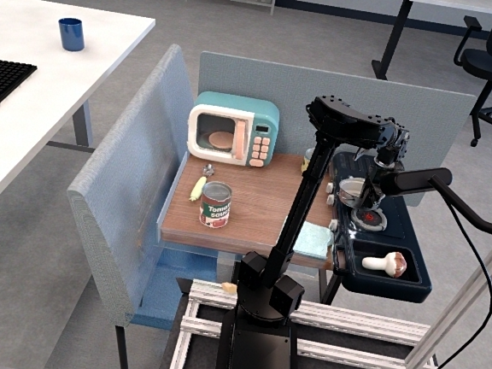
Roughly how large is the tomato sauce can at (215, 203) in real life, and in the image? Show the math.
True size ≈ 10.5 cm
Edge pixels: (213, 227), (217, 181)
Apparent size = √((217 - 213)² + (227 - 181)²) = 46 px
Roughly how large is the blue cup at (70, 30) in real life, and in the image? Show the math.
True size ≈ 12.4 cm
Edge pixels: (69, 18), (73, 52)
Apparent size = √((73 - 69)² + (52 - 18)²) = 34 px
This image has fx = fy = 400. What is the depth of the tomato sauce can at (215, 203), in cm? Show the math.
Depth = focal length · true size / apparent size = 400 · 10.5 / 46 = 91.3 cm
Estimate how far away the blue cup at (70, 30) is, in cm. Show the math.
Depth = focal length · true size / apparent size = 400 · 12.4 / 34 = 145.9 cm
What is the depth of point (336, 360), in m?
0.702
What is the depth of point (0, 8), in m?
1.726
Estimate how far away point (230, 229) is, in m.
0.906
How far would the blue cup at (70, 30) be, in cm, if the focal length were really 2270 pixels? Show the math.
Depth = focal length · true size / apparent size = 2270 · 12.4 / 34 = 827.9 cm
